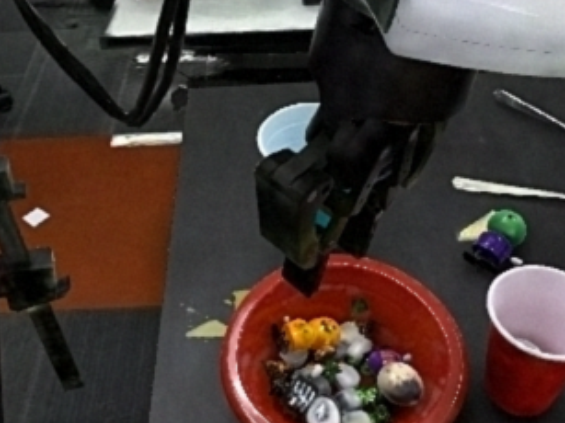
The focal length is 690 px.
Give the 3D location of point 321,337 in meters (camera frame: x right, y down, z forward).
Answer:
(0.030, 0.099, 0.556)

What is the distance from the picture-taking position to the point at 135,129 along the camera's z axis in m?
1.959

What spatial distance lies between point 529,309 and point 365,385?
136 millimetres

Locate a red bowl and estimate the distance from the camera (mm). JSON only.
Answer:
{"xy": [437, 363], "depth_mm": 523}

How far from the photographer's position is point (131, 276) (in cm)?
158.4

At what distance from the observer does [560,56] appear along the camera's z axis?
21.4cm

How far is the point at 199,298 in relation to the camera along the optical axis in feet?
2.019

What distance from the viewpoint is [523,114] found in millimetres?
784

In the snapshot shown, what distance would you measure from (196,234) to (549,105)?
43.4 cm

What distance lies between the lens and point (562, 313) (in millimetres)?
515

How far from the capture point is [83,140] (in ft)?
6.339

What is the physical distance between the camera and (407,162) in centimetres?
35.3

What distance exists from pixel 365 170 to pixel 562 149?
0.494 metres

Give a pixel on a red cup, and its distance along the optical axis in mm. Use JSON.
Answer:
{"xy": [558, 306], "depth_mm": 514}

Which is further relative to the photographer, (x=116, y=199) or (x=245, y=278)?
(x=116, y=199)

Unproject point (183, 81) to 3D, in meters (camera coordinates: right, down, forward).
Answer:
(-0.312, -0.407, 2.117)

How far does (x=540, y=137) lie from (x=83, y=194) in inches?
51.15

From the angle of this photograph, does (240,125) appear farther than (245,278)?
Yes
